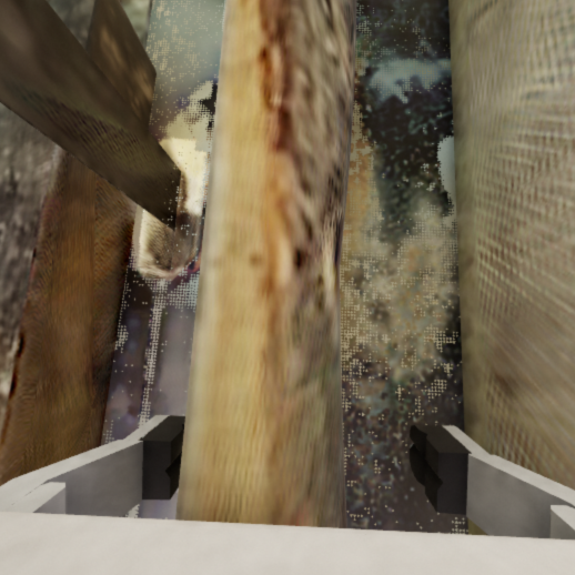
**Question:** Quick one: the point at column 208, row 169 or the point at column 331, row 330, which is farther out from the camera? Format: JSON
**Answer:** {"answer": "point at column 208, row 169"}

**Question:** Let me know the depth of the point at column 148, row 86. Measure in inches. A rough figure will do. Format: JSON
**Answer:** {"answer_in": 8}

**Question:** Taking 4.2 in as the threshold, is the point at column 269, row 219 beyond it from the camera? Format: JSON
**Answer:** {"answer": false}

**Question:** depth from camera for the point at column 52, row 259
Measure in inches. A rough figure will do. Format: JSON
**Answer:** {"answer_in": 5}

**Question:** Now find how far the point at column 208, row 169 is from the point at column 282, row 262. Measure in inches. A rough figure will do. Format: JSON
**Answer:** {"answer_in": 6}

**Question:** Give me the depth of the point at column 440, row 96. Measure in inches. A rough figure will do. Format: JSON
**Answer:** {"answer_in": 7}

